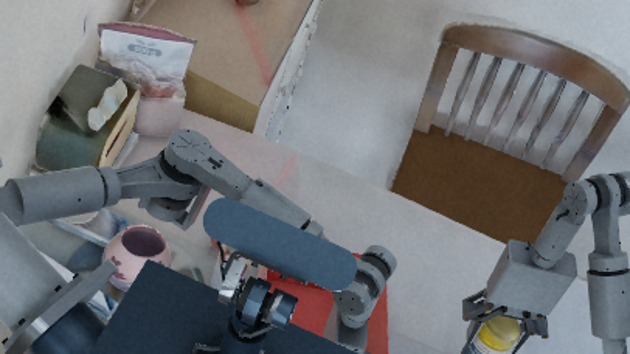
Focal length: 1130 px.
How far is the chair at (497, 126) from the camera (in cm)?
267.0
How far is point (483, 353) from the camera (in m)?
1.678
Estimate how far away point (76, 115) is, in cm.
194.6
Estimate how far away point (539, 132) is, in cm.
271.1
